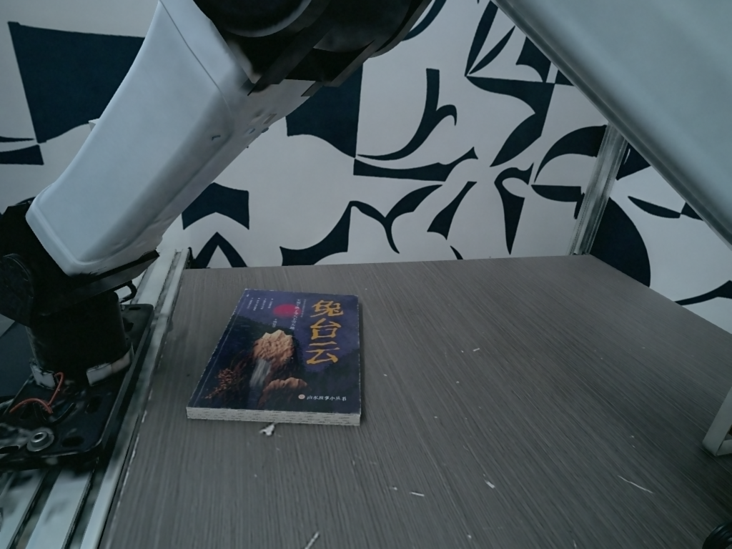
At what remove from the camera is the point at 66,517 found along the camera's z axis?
262 millimetres

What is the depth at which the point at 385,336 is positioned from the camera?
480 millimetres

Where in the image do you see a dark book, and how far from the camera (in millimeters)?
[312, 336], 444 millimeters

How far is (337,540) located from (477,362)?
245mm

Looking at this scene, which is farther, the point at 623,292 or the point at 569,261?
the point at 569,261

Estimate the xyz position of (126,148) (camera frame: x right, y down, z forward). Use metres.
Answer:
(-0.121, -0.064, 0.208)

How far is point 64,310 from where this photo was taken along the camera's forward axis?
30.8 cm

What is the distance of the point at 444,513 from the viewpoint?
287 millimetres

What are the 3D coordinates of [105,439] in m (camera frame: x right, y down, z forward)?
(-0.185, 0.117, 0.293)

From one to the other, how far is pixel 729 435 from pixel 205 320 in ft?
1.771

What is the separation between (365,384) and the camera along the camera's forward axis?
0.402m

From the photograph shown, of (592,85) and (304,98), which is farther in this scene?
(304,98)

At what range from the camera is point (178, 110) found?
18.5cm

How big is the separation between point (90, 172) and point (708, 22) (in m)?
0.269

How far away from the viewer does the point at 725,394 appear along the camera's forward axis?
435 millimetres

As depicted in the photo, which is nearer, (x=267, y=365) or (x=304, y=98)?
(x=304, y=98)

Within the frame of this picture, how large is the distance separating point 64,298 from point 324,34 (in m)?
0.235

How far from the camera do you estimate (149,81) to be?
18.6 cm
